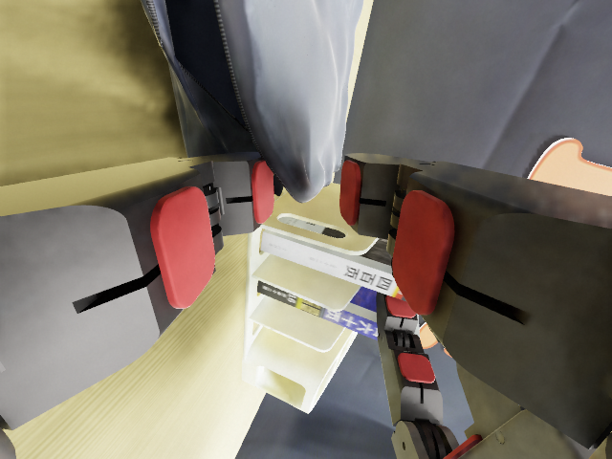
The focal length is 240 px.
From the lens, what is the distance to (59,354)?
1.93 inches

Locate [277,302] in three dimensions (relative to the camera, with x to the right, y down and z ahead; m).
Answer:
(-0.047, 0.121, 0.400)

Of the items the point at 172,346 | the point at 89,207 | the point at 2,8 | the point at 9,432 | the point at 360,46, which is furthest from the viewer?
the point at 360,46

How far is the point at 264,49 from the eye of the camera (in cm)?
10.8

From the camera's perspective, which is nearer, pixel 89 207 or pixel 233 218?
pixel 89 207

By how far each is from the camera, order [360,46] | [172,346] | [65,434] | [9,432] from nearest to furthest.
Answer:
[9,432]
[65,434]
[172,346]
[360,46]

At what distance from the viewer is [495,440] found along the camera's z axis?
12.6 cm

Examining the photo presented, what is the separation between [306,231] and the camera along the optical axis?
27.3 centimetres

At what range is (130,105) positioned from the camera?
12.0 centimetres

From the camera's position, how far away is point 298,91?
0.16 meters

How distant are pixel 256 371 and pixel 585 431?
17.79 inches

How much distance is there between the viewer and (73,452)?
15.1 centimetres

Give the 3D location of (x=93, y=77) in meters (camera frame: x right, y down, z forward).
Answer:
(-0.090, -0.064, 0.102)

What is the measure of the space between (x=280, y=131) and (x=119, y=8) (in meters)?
0.08

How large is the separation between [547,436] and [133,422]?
10.60 inches

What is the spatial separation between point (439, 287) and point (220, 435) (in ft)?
1.80

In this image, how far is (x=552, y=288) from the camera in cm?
4.3

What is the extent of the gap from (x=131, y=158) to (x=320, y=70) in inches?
5.88

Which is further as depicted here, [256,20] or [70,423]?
[70,423]

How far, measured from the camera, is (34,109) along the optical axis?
8.9 centimetres

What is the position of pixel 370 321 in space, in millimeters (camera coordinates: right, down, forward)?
(86, 124, 324)

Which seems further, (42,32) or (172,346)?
(172,346)
